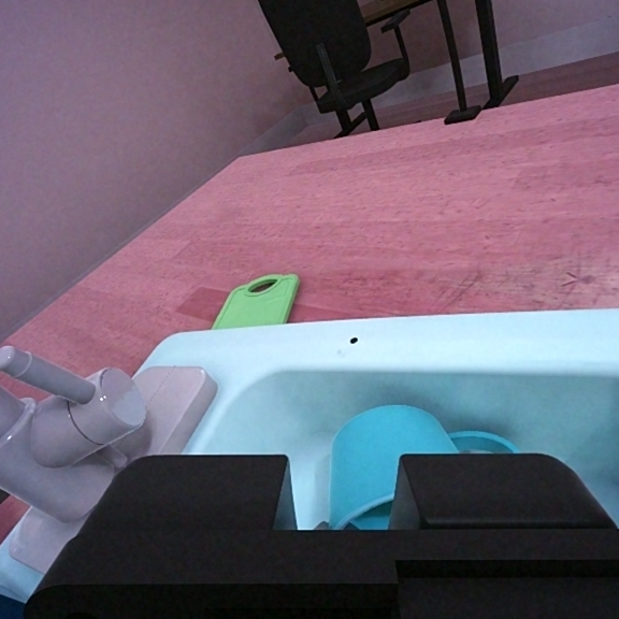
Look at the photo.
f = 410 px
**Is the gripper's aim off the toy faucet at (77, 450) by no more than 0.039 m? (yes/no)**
No

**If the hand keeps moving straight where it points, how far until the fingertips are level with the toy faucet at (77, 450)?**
5 mm

